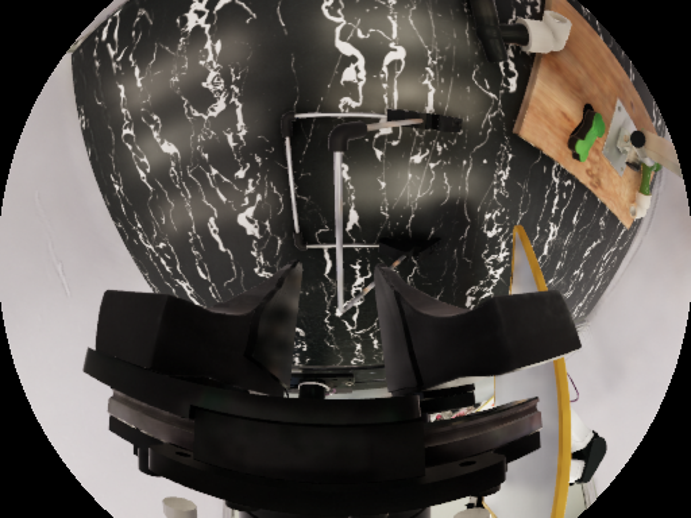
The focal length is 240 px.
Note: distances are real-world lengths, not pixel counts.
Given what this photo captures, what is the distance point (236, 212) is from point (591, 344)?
99.8 cm

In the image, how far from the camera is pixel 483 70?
16.0 cm

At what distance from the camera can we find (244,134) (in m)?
0.205

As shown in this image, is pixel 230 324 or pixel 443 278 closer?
pixel 230 324

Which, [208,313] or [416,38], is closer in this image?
[208,313]

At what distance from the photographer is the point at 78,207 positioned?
19.9 cm

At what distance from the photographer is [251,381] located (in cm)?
6.6

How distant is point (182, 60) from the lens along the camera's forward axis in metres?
0.144

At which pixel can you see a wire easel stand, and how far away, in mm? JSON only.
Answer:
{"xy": [356, 131], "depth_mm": 115}

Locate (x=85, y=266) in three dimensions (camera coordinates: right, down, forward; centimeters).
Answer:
(-41.7, 1.2, 22.1)

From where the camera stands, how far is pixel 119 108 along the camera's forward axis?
156mm

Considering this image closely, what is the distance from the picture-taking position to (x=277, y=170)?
23.2 cm

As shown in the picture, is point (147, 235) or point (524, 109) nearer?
point (524, 109)

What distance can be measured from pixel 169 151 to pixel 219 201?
0.298 ft

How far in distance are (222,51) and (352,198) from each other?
0.703 feet

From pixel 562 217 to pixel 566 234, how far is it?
43 millimetres

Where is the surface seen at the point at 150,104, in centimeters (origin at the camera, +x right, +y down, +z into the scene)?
(-22.0, -17.5, 16.6)

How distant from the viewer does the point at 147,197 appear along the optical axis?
0.236m
